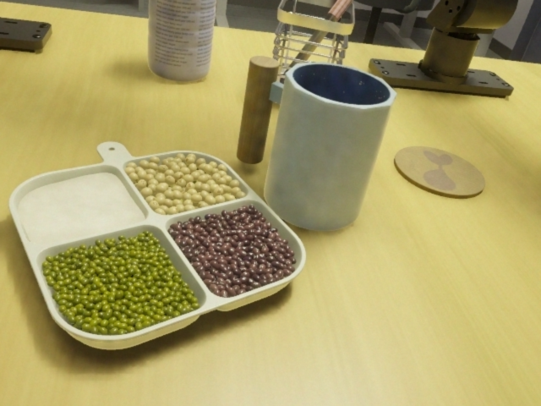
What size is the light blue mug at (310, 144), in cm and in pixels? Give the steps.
True size: about 13.0 cm
Opposite edges: (296, 225), (326, 61)
Apparent size = sqrt((326 - 296)^2 + (225 - 61)^2) = 167 px
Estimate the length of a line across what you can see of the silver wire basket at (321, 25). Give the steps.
True size: about 8.1 cm
Opposite edges: (273, 41), (348, 41)
Apparent size = 348 - 273 = 75 px
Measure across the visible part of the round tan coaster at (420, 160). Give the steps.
True size: about 8.9 cm
Opposite edges: (394, 157), (484, 187)
Apparent size = sqrt((484 - 394)^2 + (187 - 157)^2) = 95 px
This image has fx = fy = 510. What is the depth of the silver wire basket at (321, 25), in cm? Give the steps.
Depth = focal length * true size / apparent size = 510 * 8.1 / 75 = 55.1 cm
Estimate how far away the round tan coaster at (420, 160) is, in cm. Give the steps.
Depth = focal length * true size / apparent size = 510 * 8.9 / 95 = 47.8 cm
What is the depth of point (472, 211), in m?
0.46
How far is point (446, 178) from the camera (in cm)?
49.0
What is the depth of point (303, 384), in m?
0.28
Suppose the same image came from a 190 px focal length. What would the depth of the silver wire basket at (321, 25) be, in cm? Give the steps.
Depth = focal length * true size / apparent size = 190 * 8.1 / 75 = 20.5 cm
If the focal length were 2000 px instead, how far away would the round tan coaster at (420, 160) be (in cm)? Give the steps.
Depth = focal length * true size / apparent size = 2000 * 8.9 / 95 = 187.4 cm
